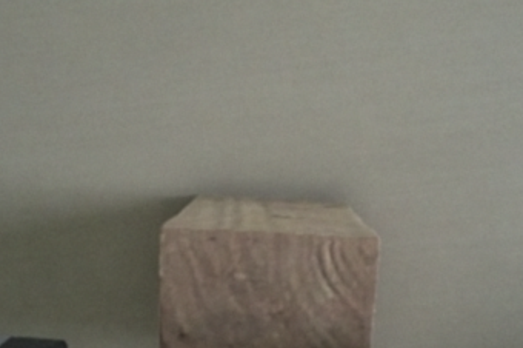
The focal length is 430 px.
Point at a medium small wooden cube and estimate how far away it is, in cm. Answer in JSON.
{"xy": [293, 347], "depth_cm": 9.8}
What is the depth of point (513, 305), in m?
0.148
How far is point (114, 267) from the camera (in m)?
0.149
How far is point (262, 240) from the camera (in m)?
0.095
